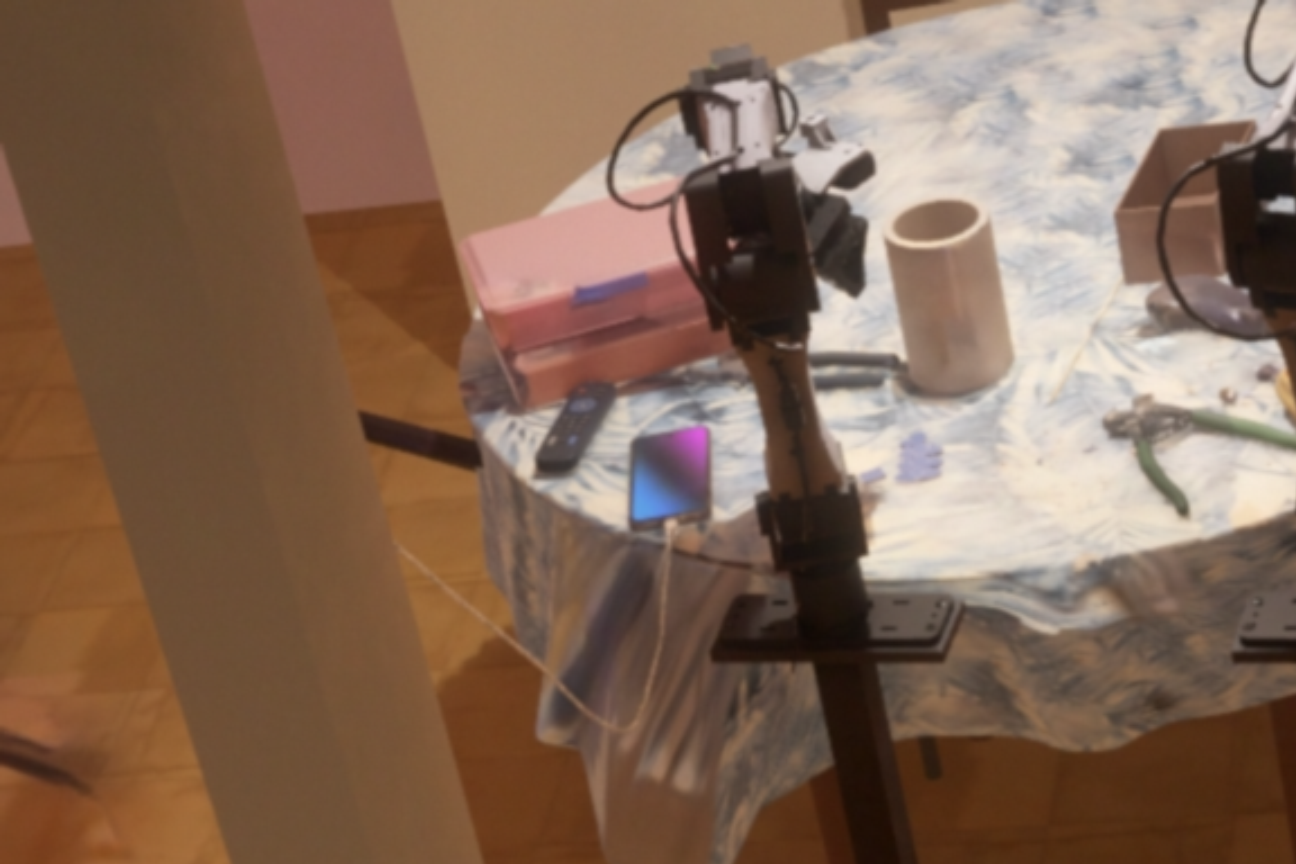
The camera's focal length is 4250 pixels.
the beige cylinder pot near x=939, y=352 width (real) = 0.10 metres
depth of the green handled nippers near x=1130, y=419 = 3.88 metres
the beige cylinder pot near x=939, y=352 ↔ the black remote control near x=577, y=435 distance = 0.35 metres
